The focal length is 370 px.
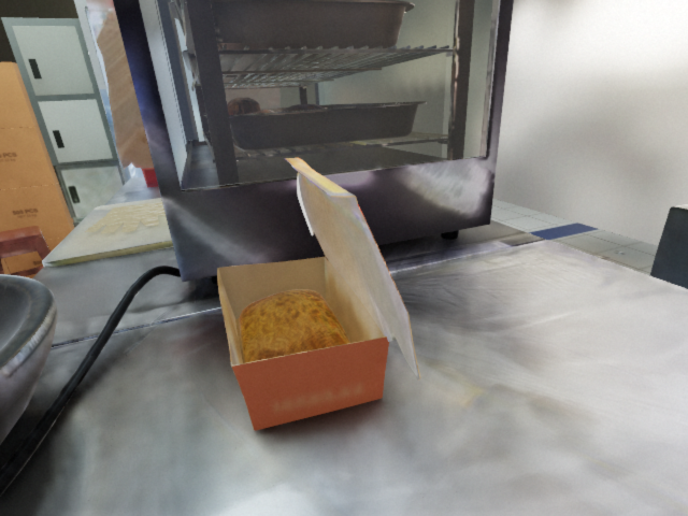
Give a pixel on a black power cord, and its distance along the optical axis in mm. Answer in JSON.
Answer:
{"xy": [27, 449], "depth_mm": 257}

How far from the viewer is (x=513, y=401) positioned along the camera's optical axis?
11.25 inches

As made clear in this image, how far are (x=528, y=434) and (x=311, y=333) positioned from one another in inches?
7.19

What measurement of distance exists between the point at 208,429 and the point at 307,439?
0.077 m

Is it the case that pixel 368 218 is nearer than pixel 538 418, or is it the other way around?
pixel 538 418

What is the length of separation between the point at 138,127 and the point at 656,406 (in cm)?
131.4

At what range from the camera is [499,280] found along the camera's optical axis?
0.475m

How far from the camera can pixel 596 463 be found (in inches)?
9.23

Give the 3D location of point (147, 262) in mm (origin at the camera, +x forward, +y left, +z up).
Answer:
(594, 316, -8)

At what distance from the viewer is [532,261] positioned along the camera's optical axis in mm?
522

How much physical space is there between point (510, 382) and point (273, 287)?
25.5cm

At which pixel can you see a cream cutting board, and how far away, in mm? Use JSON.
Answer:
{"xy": [153, 238], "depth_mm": 665}

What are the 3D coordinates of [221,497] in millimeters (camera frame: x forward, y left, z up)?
(227, 75, -147)

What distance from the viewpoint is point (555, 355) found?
33.4 centimetres

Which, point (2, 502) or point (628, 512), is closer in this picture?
point (628, 512)

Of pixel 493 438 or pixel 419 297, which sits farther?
pixel 419 297

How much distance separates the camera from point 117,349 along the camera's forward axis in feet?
1.234

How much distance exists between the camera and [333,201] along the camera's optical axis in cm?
29.3

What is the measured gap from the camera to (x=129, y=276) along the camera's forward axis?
0.546m
